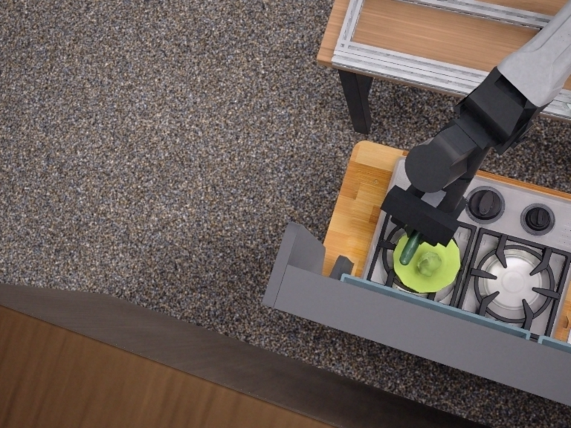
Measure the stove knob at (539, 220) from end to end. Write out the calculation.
Real size ≈ 3.6 cm
Endpoints: (529, 210), (547, 228)
Apparent size = √((547 − 529)² + (228 − 210)²) = 25 px
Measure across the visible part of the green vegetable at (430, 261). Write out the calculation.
Real size ≈ 3.8 cm
Endpoints: (419, 273), (437, 254)
Apparent size = √((437 − 419)² + (273 − 254)²) = 26 px
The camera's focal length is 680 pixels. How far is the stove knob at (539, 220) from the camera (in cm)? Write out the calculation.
Depth = focal length × real size ÷ apparent size = 680 × 3.6 ÷ 25 = 97.9 cm
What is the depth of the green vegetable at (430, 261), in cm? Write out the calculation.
Depth = focal length × real size ÷ apparent size = 680 × 3.8 ÷ 26 = 99.4 cm
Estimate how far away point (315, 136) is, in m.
1.66
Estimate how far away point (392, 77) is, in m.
1.09
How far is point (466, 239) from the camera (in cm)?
102.6
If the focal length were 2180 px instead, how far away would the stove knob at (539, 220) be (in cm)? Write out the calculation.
Depth = focal length × real size ÷ apparent size = 2180 × 3.6 ÷ 25 = 313.9 cm
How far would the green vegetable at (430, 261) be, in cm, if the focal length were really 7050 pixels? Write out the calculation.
Depth = focal length × real size ÷ apparent size = 7050 × 3.8 ÷ 26 = 1030.4 cm
